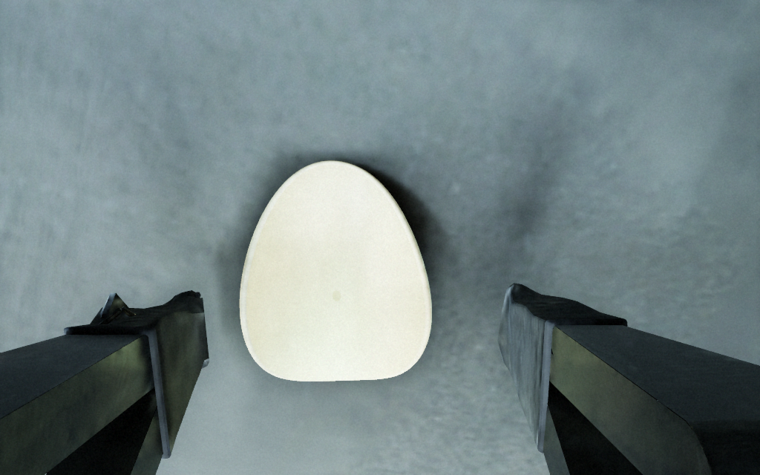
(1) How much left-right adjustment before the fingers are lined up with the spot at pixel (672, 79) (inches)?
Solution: The left/right gap between the gripper fingers and the spot at pixel (672, 79) measures 2.2 inches right.
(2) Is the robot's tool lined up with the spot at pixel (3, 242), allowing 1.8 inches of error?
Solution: nope
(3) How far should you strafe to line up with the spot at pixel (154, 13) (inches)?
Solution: Relative to the jaws, the side-to-side position of the spot at pixel (154, 13) is 1.3 inches left.
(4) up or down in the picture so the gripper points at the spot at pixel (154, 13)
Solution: The gripper, to aim squarely at the spot at pixel (154, 13), must move in the image up.
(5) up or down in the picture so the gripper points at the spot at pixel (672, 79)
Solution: In the wrist camera frame, the gripper points at the spot at pixel (672, 79) by going up.
